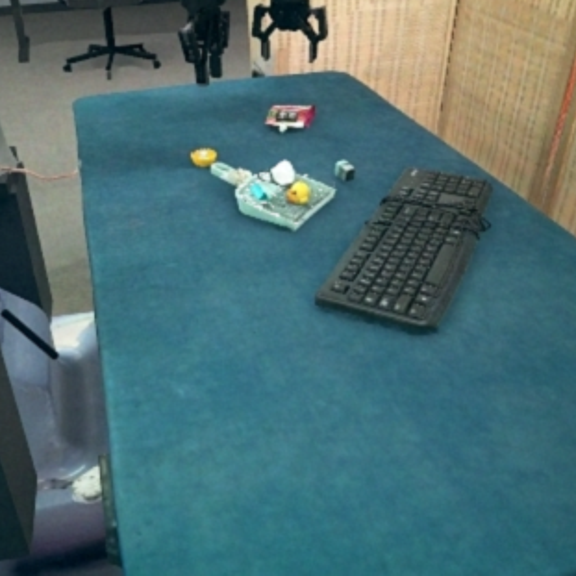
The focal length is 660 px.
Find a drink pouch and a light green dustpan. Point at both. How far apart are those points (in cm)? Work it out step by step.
Drink pouch: at (286, 112), depth ≈ 138.1 cm
Light green dustpan: at (293, 215), depth ≈ 102.0 cm
Gap across the image ≈ 25.4 cm
Depth gap = 138.1 − 102.0 = 36.1 cm
Straight-line distance = √(gap across the image² + depth gap²) = √(25.4² + 36.1²) = 44.1 cm
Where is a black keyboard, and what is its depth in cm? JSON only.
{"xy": [434, 213], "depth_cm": 100.4}
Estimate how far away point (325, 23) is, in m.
1.254
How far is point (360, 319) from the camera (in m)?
0.822
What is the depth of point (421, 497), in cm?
59.8
